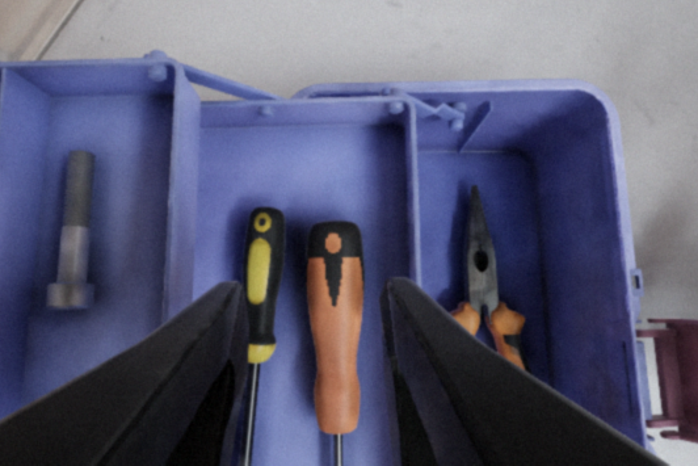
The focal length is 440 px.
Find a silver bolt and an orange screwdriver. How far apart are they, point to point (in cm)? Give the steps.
Silver bolt: pixel (71, 292), depth: about 14.4 cm
Orange screwdriver: pixel (339, 383), depth: about 16.3 cm
Offset in the image plane: about 9.6 cm
Depth offset = 16.3 - 14.4 = 1.9 cm
Total distance = sqrt(offset in the image plane^2 + depth offset^2) = sqrt(9.6^2 + 1.9^2) = 9.8 cm
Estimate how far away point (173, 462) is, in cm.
7.5
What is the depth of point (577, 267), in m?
0.222
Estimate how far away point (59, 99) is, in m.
0.169
